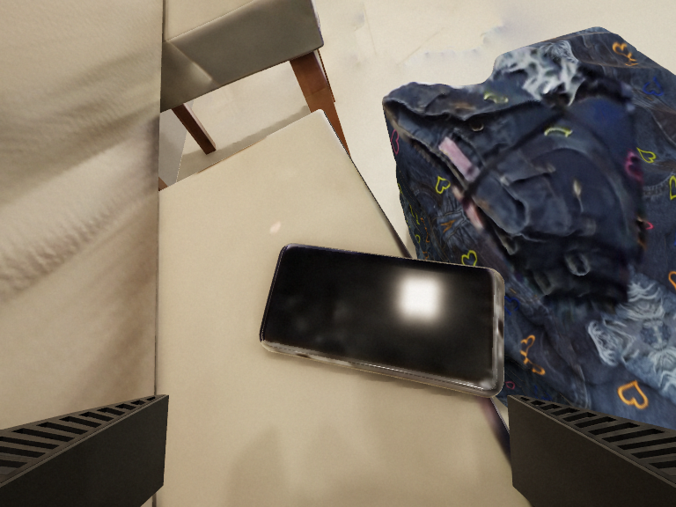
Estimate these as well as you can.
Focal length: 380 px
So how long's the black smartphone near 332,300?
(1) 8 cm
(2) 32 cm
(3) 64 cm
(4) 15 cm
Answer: (4)
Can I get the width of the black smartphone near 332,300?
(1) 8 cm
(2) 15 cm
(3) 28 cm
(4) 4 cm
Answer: (1)
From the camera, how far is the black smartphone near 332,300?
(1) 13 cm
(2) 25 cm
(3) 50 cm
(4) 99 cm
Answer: (2)
